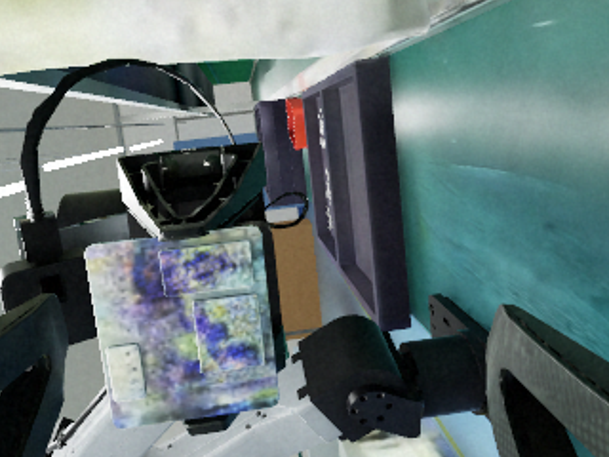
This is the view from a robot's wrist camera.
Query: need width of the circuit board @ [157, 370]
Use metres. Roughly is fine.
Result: 0.06 m
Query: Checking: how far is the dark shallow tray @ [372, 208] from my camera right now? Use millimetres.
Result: 620 mm
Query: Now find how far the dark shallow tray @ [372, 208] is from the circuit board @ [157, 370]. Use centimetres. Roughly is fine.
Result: 48 cm
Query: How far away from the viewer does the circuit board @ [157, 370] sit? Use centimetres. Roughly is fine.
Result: 17 cm
